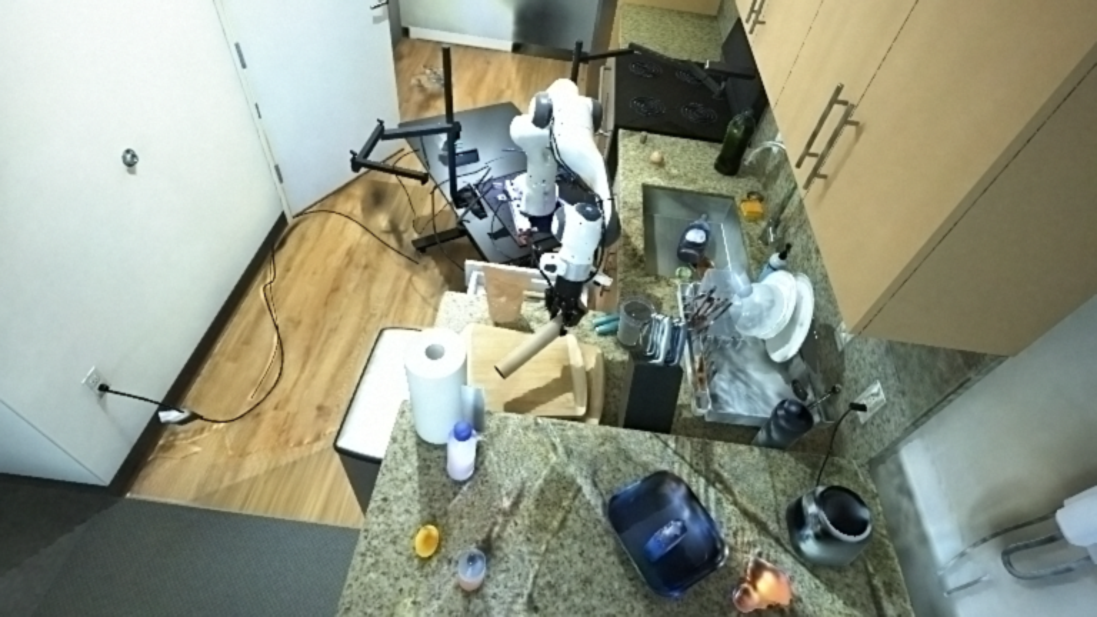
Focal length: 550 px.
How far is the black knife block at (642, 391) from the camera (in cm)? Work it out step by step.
Physical size ≈ 14.6 cm
Opposite edges: (622, 388), (678, 398)
Size in pixels = √((678 - 622)² + (398 - 388)²) = 57 px
Distance from the camera = focal length × physical size / size in pixels = 550 × 14.6 / 57 = 140.9 cm
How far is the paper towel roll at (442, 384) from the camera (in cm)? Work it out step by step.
Physical size ≈ 12.4 cm
Opposite edges: (408, 391), (467, 380)
Size in pixels = √((467 - 408)² + (391 - 380)²) = 60 px
Distance from the camera = focal length × physical size / size in pixels = 550 × 12.4 / 60 = 113.7 cm
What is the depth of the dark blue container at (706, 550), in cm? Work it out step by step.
Physical size ≈ 19.9 cm
Opposite edges: (628, 556), (704, 506)
Size in pixels = √((704 - 628)² + (556 - 506)²) = 91 px
Distance from the camera = focal length × physical size / size in pixels = 550 × 19.9 / 91 = 120.3 cm
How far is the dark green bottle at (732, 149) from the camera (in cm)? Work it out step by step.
Physical size ≈ 26.0 cm
Opposite edges: (722, 175), (747, 115)
Size in pixels = √((747 - 722)² + (175 - 115)²) = 65 px
Distance from the camera = focal length × physical size / size in pixels = 550 × 26.0 / 65 = 220.0 cm
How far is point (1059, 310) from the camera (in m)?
0.924
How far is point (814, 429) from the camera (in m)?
1.576
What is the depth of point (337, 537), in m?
2.051
